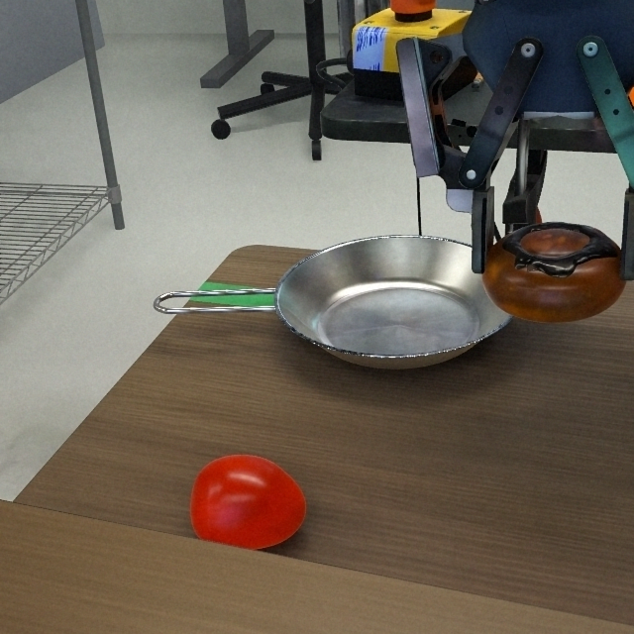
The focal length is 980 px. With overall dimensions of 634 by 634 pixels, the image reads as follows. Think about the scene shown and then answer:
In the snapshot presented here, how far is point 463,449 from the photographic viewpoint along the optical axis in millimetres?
456

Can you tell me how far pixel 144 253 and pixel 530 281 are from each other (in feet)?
6.348

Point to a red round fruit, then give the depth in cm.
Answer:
(265,511), 38.9 cm

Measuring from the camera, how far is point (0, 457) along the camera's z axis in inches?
64.63

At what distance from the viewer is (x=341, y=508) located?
1.399 feet

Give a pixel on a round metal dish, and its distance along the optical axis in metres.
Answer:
[368, 306], 0.574 metres

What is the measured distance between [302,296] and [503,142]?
0.582 feet

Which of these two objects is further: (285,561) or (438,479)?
(438,479)

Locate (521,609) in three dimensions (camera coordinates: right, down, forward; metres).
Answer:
(0.042, 0.061, 0.202)

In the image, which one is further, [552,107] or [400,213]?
[400,213]

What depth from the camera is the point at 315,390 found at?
1.659 ft

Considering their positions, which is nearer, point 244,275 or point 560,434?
point 560,434

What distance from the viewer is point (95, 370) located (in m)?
1.854

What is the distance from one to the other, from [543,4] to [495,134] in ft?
0.183

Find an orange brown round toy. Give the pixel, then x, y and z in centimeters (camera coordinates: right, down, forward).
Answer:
(576, 264), at (11.0, -2.3, 41.6)

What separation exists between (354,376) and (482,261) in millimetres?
110

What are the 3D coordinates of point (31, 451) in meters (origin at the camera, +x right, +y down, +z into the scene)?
(-0.483, 0.227, 1.650)

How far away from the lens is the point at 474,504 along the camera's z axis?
1.387ft

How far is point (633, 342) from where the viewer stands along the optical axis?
1.722 feet

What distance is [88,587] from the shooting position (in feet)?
0.709
